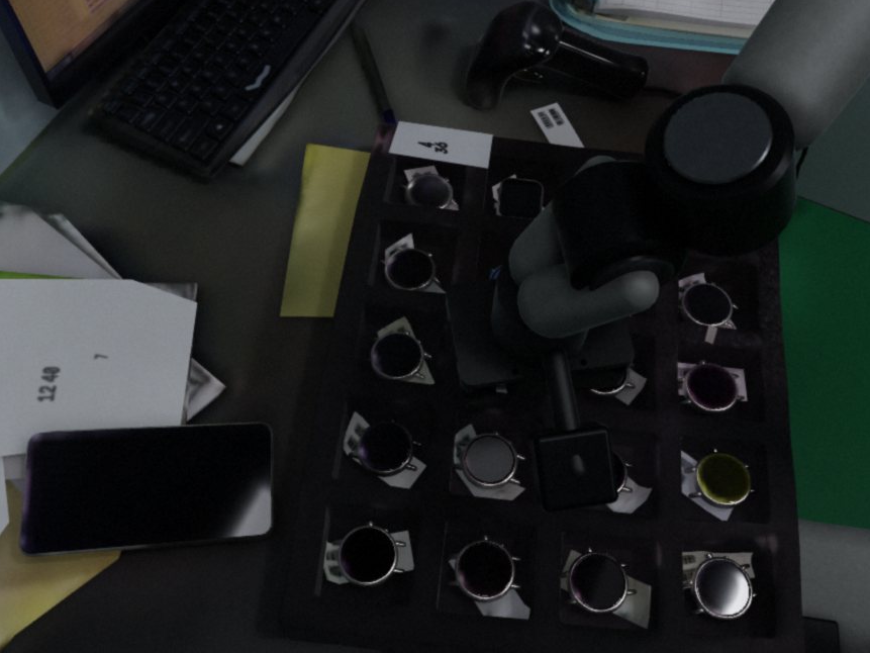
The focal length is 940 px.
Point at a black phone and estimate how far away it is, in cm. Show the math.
Location: (198, 490)
Edges: (22, 494), (273, 484)
Apparent span = sqrt((273 - 22)^2 + (494 - 484)^2) = 251 px
Physical span: about 16.5 cm
Distance from the camera = focal length * physical span / apparent span = 940 * 16.5 / 251 = 61.8 cm
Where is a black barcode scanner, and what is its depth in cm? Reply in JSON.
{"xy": [507, 35], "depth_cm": 80.3}
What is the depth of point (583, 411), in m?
0.658
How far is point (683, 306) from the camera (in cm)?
72.4
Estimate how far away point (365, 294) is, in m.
0.702
